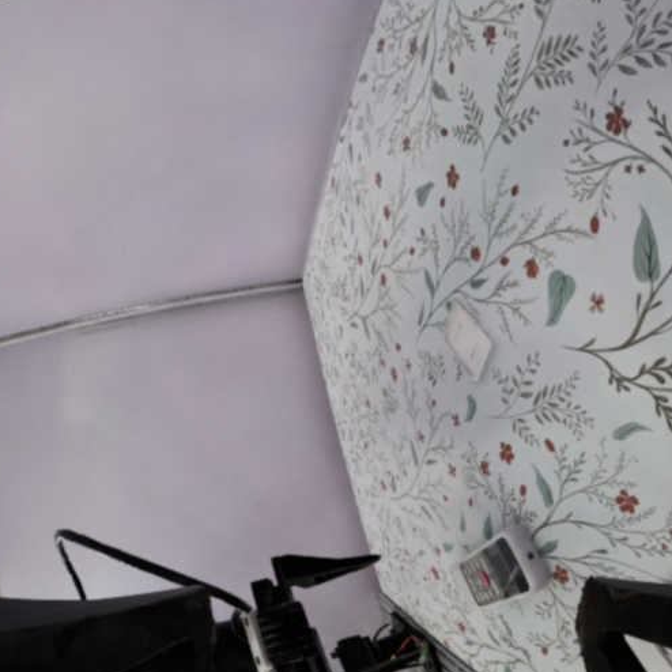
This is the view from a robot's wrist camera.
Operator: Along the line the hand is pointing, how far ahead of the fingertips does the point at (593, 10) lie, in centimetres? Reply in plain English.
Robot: About 4 cm.
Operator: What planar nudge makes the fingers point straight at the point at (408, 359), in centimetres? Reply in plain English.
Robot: Slide 2 cm to the right and 6 cm up.
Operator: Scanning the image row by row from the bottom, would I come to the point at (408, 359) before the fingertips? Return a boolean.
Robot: False.
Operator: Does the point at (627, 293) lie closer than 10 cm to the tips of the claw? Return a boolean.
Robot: False
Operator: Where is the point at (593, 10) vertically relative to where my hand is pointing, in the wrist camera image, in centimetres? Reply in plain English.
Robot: 22 cm up in the tool frame.
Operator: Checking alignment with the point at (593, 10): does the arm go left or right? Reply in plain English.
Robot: That's right.
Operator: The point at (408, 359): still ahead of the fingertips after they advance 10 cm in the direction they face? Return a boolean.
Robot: True
